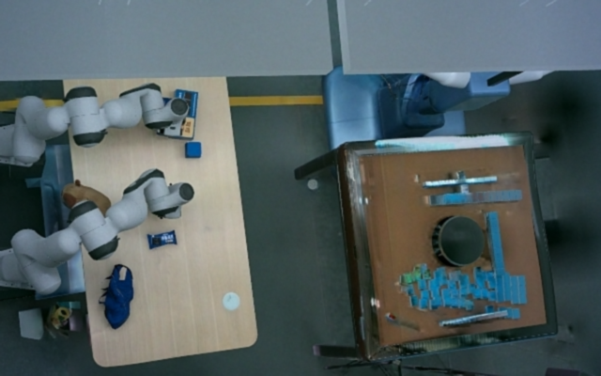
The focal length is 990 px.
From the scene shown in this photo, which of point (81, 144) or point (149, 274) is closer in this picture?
point (81, 144)

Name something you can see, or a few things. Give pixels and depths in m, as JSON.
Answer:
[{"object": "blue snack packet", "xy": [169, 237], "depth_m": 4.143}, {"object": "blue cloth", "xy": [123, 296], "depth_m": 4.015}]

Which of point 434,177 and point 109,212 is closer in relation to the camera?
point 109,212

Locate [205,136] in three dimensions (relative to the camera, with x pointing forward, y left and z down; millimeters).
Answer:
(4265, 412, -221)

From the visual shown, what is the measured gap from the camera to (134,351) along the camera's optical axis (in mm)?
4066

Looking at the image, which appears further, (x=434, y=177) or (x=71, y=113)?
(x=434, y=177)

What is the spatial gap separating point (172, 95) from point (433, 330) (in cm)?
155.4

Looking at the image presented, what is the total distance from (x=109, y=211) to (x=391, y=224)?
143.3 cm

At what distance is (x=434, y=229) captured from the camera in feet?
14.708

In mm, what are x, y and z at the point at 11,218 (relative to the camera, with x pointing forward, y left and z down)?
(4630, 1354, 143)

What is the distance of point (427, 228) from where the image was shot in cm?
447.5

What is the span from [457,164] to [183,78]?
1.317 m

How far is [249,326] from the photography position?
421.5 cm

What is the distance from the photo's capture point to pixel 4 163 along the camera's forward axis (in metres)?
3.996

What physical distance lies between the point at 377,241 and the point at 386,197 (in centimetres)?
20.0

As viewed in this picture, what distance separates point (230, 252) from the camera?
13.885ft

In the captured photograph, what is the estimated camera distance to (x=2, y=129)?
13.157ft

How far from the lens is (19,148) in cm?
366.3
